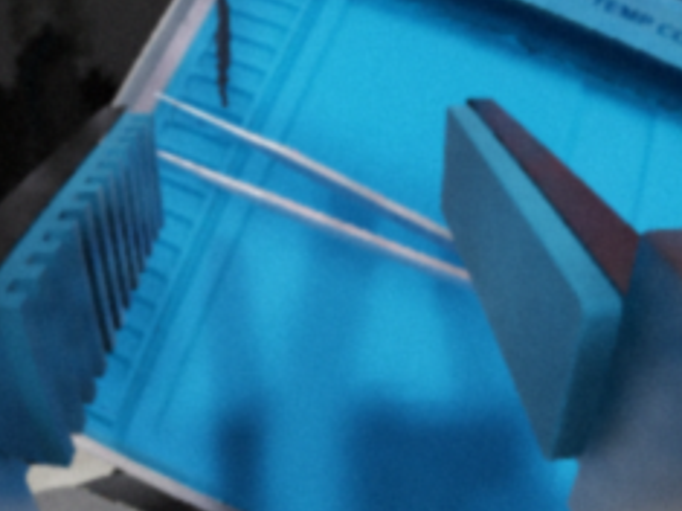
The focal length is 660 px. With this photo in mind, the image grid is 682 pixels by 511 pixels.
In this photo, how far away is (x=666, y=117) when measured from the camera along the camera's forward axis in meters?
0.144

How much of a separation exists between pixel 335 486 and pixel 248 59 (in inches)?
3.77

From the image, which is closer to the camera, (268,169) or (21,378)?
(21,378)

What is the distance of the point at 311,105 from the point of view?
0.143 m

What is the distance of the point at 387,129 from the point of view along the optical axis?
0.142 metres

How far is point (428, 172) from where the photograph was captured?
0.459ft

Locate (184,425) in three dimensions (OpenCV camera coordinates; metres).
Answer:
(-0.031, 0.034, 0.127)

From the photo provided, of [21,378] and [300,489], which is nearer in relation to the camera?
[21,378]

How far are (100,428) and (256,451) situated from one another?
0.033m

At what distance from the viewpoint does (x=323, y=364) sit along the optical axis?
13.0 centimetres

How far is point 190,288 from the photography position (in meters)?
0.134

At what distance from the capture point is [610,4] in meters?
0.123

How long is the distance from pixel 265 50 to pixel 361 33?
23 millimetres

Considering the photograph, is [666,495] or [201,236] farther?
[201,236]

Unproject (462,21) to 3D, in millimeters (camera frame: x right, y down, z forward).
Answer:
(30, -56, 149)

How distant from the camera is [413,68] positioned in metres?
0.146
